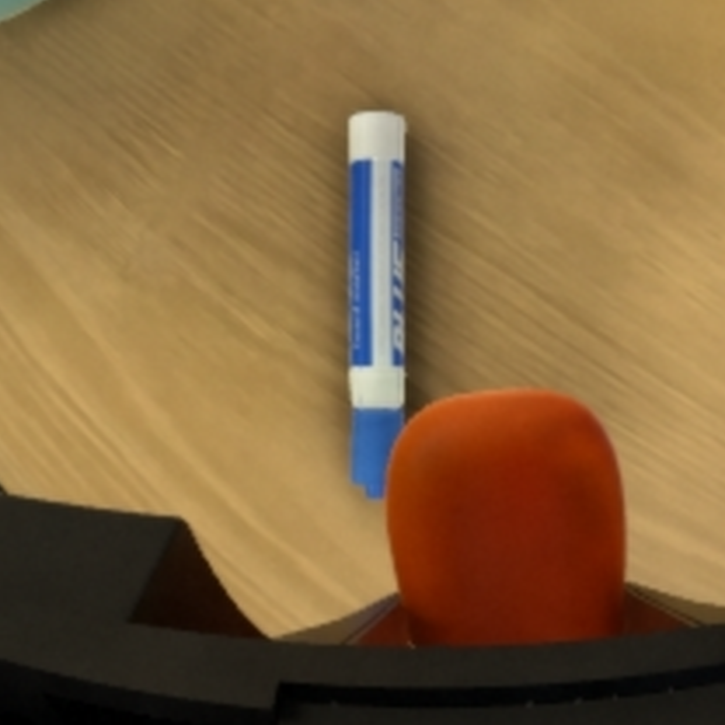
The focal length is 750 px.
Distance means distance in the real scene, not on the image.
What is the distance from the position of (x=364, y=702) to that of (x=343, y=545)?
0.684 ft

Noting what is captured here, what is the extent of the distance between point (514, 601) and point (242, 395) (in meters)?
0.135

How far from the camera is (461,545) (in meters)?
0.140

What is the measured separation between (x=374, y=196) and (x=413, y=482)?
0.362ft

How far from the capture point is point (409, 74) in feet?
0.790

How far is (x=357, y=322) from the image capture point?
22.8 centimetres

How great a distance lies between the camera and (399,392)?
0.229 m

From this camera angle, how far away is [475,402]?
5.74 inches

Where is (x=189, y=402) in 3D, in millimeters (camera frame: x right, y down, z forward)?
(-59, 15, 254)

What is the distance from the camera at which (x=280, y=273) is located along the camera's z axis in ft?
0.815

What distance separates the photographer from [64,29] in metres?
0.264

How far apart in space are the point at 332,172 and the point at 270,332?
58 mm

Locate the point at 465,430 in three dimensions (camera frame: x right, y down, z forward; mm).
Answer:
(19, 13, 141)

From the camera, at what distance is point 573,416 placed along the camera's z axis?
5.57 inches

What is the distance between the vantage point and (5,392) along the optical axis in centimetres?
26.7

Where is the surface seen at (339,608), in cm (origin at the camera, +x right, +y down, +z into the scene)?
(-0.9, 8.4, 24.6)

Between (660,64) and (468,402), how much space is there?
157 millimetres
